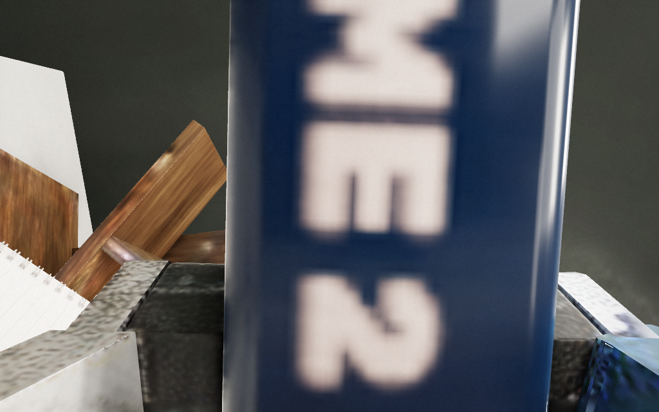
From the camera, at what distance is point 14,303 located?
272 millimetres

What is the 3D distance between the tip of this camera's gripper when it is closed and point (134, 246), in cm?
43.9

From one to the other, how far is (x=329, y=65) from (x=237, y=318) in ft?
0.065

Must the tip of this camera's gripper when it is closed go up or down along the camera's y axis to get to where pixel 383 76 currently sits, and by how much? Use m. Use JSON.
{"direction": "up", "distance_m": 0.023}

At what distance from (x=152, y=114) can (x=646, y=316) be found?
0.963 meters

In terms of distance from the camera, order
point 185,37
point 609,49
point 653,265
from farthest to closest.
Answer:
1. point 653,265
2. point 609,49
3. point 185,37

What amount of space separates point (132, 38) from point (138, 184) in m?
0.411

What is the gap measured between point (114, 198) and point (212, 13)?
1.102ft

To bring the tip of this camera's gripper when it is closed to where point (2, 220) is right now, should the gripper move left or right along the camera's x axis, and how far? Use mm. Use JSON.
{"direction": "left", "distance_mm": 304}

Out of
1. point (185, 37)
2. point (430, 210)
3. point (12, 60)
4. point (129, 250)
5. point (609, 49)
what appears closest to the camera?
point (430, 210)

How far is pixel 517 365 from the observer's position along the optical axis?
0.035m

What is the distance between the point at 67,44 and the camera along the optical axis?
2.351ft

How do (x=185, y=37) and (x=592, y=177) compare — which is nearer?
(x=185, y=37)

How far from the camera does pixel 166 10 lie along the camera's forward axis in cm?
72.0

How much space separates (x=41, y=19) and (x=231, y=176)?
84.7cm

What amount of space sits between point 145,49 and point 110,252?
0.441 meters

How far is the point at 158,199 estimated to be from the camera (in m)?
0.442

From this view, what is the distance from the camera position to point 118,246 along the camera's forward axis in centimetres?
40.5

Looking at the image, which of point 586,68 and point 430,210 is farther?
point 586,68

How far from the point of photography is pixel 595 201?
831 mm

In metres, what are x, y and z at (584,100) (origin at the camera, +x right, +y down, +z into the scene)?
(0.437, -0.180, 0.798)

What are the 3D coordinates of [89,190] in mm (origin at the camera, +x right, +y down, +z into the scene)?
(-391, -25, 757)

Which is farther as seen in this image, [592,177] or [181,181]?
[592,177]

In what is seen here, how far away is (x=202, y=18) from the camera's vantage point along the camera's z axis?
0.726 metres

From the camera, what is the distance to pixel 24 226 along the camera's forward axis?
1.511ft

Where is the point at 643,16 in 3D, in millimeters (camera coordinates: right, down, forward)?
(528, -318, 782)

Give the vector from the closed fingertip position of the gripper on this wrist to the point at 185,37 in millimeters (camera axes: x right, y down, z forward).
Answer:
(-229, -278, 666)
